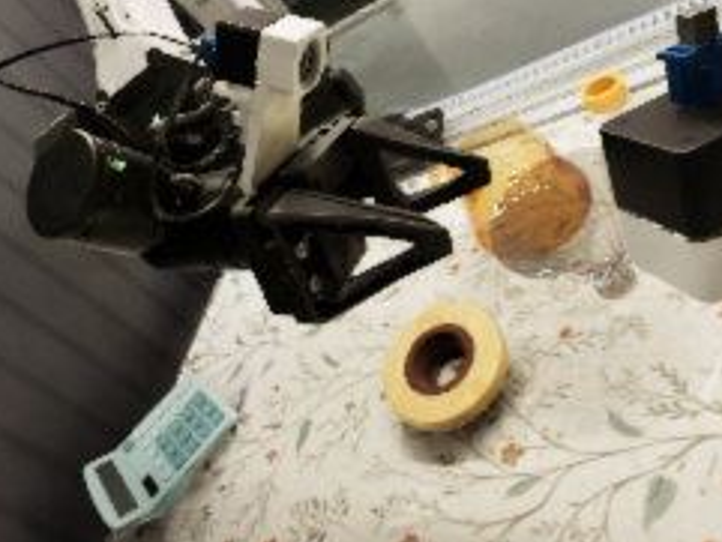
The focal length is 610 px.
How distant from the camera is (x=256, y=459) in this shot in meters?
0.572

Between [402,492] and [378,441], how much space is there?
0.157 feet

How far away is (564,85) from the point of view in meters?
0.623

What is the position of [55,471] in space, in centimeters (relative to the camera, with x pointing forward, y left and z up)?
(66.8, 33.3, -20.8)

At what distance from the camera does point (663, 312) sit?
427mm

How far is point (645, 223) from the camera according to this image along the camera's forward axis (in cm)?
16.7

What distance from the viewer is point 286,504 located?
0.522 m

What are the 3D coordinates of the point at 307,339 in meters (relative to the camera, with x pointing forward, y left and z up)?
(0.628, 0.059, -0.063)

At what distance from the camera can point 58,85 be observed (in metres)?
0.736

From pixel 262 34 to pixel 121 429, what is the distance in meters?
0.613

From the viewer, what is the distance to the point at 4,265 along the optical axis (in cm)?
64.7

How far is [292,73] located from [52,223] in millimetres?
144

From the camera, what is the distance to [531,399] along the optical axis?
0.448 m

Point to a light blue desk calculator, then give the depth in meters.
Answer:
(166, 441), 0.627 meters
